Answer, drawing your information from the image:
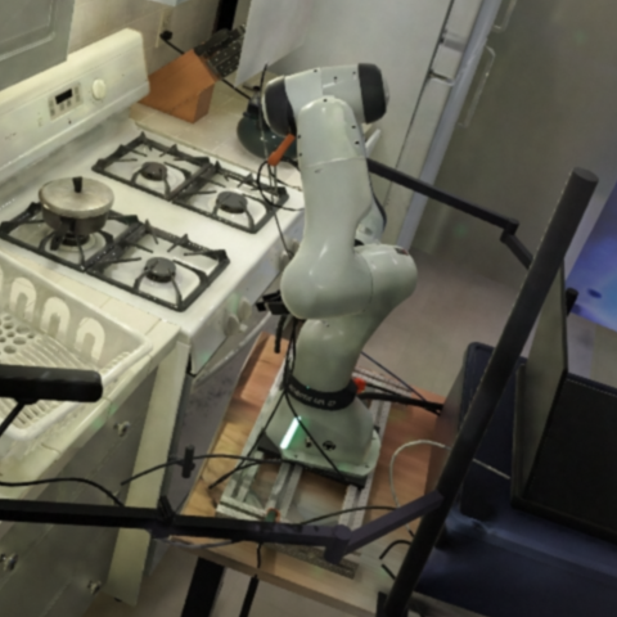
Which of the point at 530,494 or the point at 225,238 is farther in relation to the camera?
the point at 225,238

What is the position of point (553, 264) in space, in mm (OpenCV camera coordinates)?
(292, -53, 1109)

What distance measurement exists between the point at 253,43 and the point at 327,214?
115.7 cm

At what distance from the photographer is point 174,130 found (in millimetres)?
2582

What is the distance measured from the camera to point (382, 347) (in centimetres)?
364.5

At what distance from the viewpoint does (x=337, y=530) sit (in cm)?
118.3

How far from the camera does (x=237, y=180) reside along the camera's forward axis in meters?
2.471

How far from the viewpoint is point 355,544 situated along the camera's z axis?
3.975ft

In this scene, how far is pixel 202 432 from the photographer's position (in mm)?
2242

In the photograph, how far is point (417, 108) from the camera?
3075 mm

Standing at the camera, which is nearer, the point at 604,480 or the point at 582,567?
the point at 582,567

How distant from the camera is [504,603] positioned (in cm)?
150.2

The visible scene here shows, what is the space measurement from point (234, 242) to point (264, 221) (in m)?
0.130

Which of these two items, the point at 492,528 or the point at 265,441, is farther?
the point at 265,441

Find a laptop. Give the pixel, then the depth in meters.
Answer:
(615, 472), 1.556 meters

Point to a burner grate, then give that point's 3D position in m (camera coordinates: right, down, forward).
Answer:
(185,194), at (-0.304, -0.281, 2.289)

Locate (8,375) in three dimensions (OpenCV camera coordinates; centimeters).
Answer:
(-34.9, 7.8, 107.8)

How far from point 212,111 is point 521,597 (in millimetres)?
1764

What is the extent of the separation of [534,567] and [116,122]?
1.637 meters

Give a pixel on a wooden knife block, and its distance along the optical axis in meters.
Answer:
(185,85), 2.592 meters
